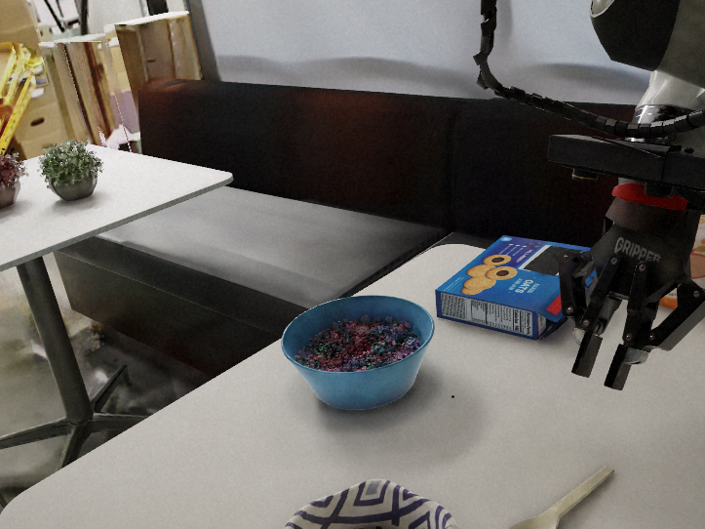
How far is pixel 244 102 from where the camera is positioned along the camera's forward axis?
2.321m

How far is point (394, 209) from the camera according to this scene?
1985 millimetres

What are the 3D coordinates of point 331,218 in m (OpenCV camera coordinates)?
(-0.060, -0.130, 2.067)

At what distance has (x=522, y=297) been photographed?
914 millimetres

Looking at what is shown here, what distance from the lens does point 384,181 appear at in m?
1.987

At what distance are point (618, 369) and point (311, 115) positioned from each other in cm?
165.1

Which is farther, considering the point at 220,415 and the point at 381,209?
the point at 381,209

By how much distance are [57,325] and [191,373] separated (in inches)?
23.84

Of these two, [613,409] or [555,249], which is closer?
[613,409]

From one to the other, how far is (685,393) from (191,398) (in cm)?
55.2

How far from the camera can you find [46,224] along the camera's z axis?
1.546 metres

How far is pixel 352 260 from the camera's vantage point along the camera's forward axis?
5.879 feet

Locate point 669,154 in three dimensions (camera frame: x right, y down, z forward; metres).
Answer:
(0.224, -0.077, 0.514)

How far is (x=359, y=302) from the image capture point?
0.916 m

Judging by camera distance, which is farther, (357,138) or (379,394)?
(357,138)

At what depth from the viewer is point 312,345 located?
87.9 centimetres

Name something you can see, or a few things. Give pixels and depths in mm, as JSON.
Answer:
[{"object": "blue bowl", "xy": [368, 390], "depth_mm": 785}, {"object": "green plant", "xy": [70, 176], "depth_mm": 1644}, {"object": "cream spoon", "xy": [545, 525], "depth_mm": 619}, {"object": "blue snack box", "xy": [515, 271], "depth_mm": 978}]

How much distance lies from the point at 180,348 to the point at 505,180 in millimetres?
1104
